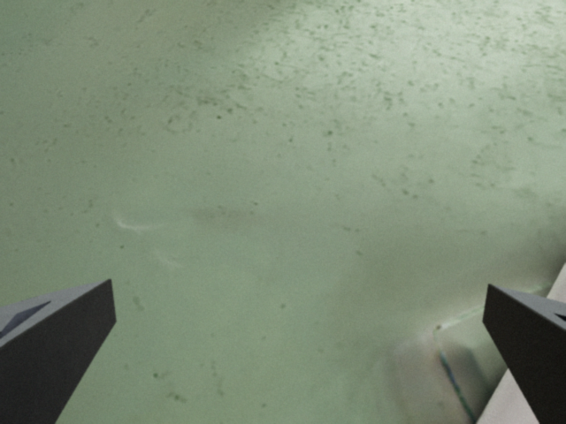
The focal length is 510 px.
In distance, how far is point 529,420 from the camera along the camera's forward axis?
23.8 cm

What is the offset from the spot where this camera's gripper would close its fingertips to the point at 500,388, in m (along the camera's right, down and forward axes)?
(0.110, 0.064, 0.143)

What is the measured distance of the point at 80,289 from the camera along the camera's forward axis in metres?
0.113

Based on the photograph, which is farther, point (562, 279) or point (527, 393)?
point (562, 279)

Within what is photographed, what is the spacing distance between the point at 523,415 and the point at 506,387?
0.066 ft

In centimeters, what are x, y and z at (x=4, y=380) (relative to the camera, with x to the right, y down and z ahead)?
(-4.5, 2.7, 8.3)

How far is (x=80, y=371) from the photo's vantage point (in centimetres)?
10.8

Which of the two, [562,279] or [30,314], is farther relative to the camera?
[562,279]

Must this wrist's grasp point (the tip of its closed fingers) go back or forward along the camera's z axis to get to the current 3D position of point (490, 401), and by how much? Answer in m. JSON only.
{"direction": "forward", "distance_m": 0.145}

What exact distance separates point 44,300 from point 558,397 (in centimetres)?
10.1

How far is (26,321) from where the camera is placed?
0.094m

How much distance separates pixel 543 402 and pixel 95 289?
3.69 inches

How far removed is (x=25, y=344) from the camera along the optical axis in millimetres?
88

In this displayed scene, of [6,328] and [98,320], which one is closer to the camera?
[6,328]

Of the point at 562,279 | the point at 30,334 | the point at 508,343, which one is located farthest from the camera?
the point at 562,279

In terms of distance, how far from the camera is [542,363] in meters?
0.097

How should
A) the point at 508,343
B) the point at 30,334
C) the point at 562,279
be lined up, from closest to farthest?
the point at 30,334, the point at 508,343, the point at 562,279

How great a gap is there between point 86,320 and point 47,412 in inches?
0.77

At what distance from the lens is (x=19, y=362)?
8.7cm

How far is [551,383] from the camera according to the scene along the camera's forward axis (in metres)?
0.095

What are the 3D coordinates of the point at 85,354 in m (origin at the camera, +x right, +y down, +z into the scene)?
(-0.042, 0.030, 0.110)

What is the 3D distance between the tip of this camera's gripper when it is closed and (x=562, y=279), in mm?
214

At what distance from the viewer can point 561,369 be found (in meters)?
0.092

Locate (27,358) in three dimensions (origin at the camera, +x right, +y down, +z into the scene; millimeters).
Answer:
(-44, 25, 89)

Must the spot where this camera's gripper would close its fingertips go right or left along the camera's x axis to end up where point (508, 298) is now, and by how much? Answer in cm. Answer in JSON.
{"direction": "right", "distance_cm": 4.5}
